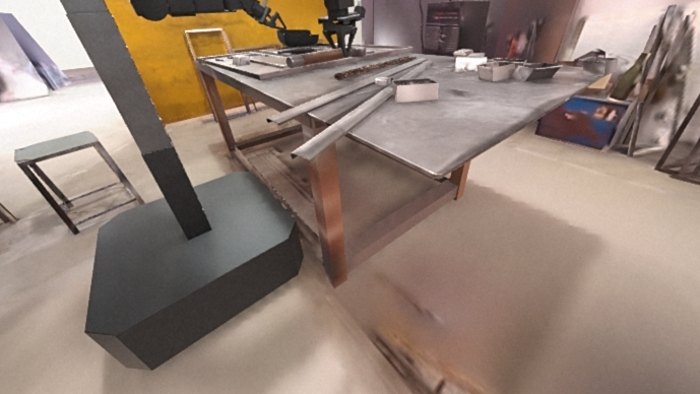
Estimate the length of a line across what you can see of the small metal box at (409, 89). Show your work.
Real size ≈ 10.5 cm
Endpoints: (393, 91), (437, 88)
Apparent size = sqrt((437 - 393)^2 + (91 - 88)^2) = 44 px
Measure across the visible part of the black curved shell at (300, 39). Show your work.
Real size ≈ 28.4 cm
Endpoints: (278, 39), (319, 39)
Apparent size = 319 - 278 = 41 px
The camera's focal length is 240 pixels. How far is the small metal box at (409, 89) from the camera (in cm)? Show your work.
Depth = focal length * real size / apparent size = 240 * 10.5 / 44 = 57.3 cm
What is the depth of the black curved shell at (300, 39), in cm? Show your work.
Depth = focal length * real size / apparent size = 240 * 28.4 / 41 = 166.2 cm
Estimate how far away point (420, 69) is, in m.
0.89
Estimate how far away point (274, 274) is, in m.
0.89
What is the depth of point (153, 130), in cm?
69.9
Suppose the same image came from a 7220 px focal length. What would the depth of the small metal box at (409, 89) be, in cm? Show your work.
Depth = focal length * real size / apparent size = 7220 * 10.5 / 44 = 1723.0 cm
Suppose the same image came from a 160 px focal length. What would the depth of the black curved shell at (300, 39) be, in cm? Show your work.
Depth = focal length * real size / apparent size = 160 * 28.4 / 41 = 110.8 cm
